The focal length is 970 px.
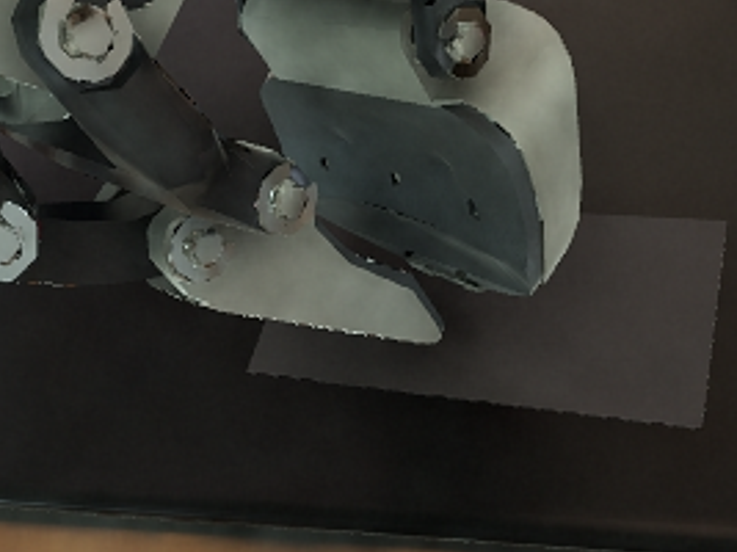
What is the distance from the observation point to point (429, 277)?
0.562 feet

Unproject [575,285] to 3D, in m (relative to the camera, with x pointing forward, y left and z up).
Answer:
(0.161, -0.035, -0.002)

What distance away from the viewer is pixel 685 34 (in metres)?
0.189

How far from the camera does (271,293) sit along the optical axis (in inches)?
5.11

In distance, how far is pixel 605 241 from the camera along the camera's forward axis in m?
0.164

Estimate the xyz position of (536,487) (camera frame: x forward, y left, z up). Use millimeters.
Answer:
(145, -26, -32)

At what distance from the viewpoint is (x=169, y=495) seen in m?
0.164

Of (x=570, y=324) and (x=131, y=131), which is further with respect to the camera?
(x=570, y=324)

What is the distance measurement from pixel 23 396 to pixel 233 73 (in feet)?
0.279

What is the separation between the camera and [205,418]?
0.171 metres

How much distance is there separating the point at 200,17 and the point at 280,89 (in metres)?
0.090

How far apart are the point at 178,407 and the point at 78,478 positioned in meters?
0.021

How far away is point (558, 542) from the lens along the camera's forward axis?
0.139 metres

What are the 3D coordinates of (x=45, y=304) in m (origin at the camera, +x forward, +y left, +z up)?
(0.199, 0.064, -0.006)

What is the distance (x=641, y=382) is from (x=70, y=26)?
0.322 ft

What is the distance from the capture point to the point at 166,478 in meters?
0.166

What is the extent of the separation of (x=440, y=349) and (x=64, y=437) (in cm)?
7.1

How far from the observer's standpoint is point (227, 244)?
0.122 metres

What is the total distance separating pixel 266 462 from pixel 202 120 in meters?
0.076
